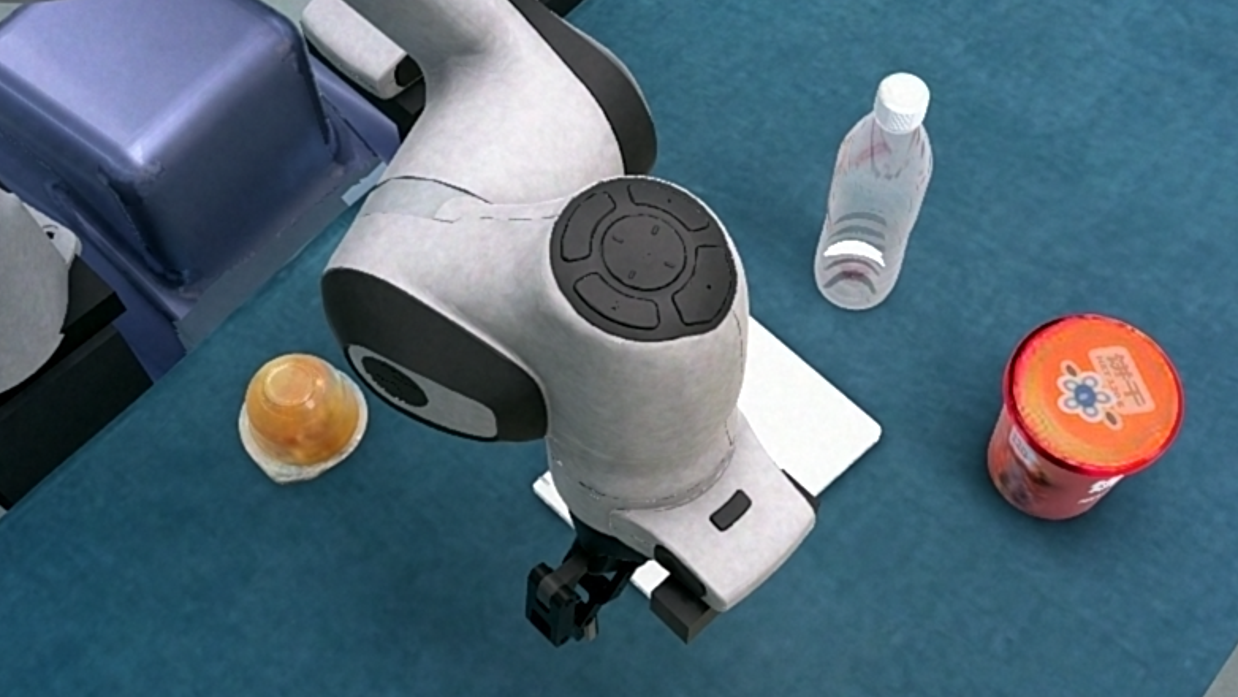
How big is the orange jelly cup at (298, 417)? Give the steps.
Real span: about 9.0 cm
Edges: (255, 460), (343, 373)
Span in pixels = sqrt((343 - 255)^2 + (460 - 373)^2) = 124 px
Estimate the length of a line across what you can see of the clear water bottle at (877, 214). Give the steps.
Real span: about 6.1 cm
Edges: (828, 201), (913, 224)
Span in pixels = sqrt((913 - 828)^2 + (224 - 201)^2) = 88 px
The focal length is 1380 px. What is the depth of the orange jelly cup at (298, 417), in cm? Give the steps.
Depth = focal length * real span / span in pixels = 1380 * 9.0 / 124 = 100.2 cm
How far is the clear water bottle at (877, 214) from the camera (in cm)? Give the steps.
Depth = focal length * real span / span in pixels = 1380 * 6.1 / 88 = 95.7 cm
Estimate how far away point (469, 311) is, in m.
0.53
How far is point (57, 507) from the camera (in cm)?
97.1
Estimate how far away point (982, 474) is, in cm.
100.4
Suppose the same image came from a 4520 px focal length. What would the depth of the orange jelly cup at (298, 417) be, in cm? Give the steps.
Depth = focal length * real span / span in pixels = 4520 * 9.0 / 124 = 328.1 cm
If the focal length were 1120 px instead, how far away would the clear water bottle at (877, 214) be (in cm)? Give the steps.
Depth = focal length * real span / span in pixels = 1120 * 6.1 / 88 = 77.6 cm
